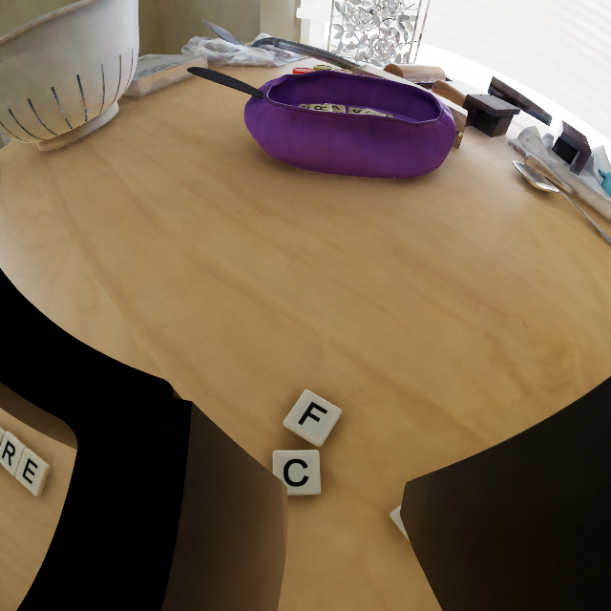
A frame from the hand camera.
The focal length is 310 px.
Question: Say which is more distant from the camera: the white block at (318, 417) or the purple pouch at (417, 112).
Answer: That's the purple pouch.

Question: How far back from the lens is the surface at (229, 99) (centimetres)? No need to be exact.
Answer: Close to 31 cm.

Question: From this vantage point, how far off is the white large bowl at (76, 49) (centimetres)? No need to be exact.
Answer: Looks like 16 cm.

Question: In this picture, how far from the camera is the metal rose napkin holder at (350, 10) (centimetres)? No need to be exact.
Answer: Looks like 34 cm.

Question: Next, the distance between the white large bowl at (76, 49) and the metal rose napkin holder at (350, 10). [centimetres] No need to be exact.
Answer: They're about 42 cm apart.

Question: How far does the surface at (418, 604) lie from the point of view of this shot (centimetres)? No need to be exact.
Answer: That's 8 cm.

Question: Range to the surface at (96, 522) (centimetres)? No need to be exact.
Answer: About 1 cm from the camera.

